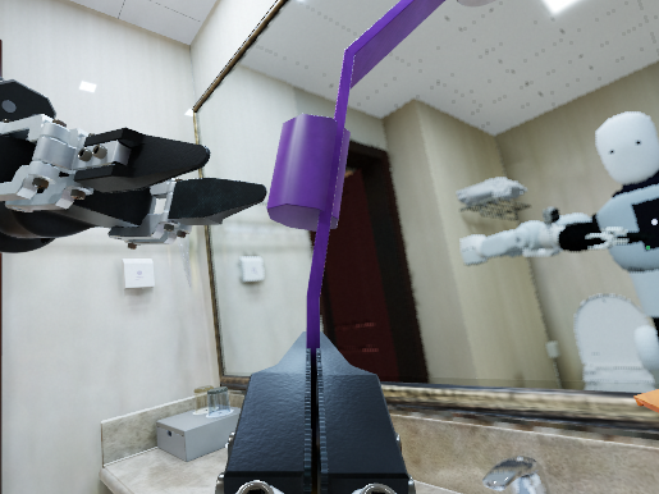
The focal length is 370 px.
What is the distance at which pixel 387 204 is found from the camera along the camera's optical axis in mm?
781

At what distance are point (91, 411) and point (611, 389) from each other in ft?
4.268

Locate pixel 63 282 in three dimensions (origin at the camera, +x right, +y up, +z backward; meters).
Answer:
(-0.846, -0.112, -1.121)

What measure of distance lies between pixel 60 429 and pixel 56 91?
110.3cm

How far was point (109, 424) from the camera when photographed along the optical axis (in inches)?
43.86

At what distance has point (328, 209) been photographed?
0.349 feet

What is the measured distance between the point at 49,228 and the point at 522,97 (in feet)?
2.120

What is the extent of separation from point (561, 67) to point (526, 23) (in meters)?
0.097

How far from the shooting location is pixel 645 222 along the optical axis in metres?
0.490

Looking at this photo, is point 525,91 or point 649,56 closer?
point 649,56

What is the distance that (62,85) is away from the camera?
48.78 inches

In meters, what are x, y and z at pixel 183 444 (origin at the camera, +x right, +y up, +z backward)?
(-0.420, -0.567, -1.032)

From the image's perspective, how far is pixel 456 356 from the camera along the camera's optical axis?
2.198ft

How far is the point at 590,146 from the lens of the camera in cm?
53.1

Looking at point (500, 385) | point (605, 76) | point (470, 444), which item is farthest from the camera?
point (470, 444)

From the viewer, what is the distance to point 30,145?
6.32 inches

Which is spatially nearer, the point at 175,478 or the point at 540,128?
the point at 540,128
